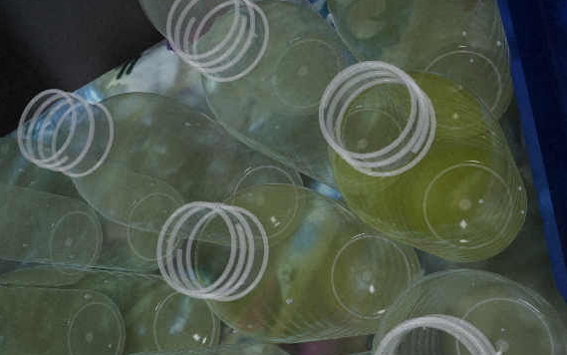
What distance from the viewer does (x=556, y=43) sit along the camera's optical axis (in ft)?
1.058

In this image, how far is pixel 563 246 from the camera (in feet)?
0.904

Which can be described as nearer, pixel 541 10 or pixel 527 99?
pixel 527 99

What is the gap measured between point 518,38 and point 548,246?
0.347 ft

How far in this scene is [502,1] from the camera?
308mm

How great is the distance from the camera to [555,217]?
278mm

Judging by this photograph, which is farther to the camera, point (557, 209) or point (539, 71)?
point (539, 71)

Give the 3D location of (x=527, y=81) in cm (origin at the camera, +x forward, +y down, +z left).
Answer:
(29.7, -4.8, -12.1)

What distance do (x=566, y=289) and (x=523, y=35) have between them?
0.129 m

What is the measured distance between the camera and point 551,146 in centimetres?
29.5

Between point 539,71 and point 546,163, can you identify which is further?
point 539,71

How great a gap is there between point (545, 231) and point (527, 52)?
0.093m

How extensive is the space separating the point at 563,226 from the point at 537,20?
0.118 m

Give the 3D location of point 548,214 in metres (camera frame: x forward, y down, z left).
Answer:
(0.279, 0.017, -0.123)

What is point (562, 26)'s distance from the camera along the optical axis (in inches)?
12.71

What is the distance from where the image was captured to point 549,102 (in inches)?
12.14

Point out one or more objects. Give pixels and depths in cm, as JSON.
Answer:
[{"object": "yellow-green bottle", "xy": [409, 144], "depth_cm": 16.9}]

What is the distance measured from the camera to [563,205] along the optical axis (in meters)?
0.287
